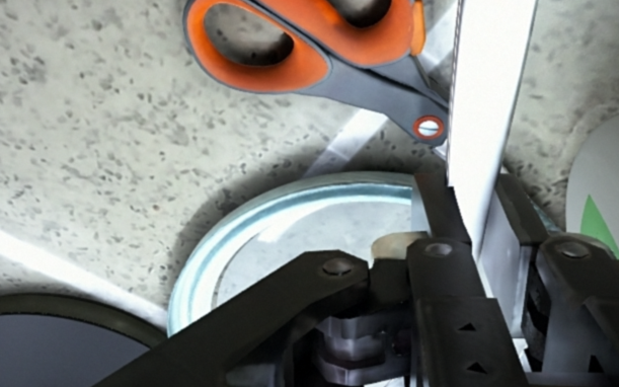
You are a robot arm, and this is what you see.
Tell me the distance from the viewpoint to the silver spoon at 479,70.
Answer:
136 millimeters
Work out how far the spot at pixel 147,88 is from the camera's viewpoint.
Answer:
270 millimeters
How far does the camera sit from the spot at pixel 28,45?
Answer:
262 millimeters
Which one is deeper in the image, the spot at pixel 343,118 or the spot at pixel 220,327?
Answer:
The spot at pixel 343,118
